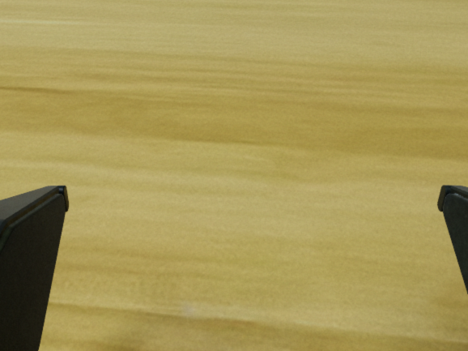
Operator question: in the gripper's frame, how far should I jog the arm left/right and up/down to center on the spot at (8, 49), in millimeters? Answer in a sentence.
In the gripper's frame, pointing the fingers straight at the spot at (8, 49) calls for a shift of 116 mm to the left and 36 mm down.
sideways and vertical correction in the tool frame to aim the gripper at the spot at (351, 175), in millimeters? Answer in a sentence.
To line the gripper up with the spot at (351, 175) in its own frame, it should move 48 mm to the right and 54 mm down.
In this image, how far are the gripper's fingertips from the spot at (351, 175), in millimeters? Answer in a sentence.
The Euclidean distance from the gripper fingertips to the spot at (351, 175) is 118 mm.
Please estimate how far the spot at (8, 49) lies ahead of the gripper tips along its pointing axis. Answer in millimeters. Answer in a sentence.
Moving straight along its axis, the tool tip reaches the level of the spot at (8, 49) after 191 mm.
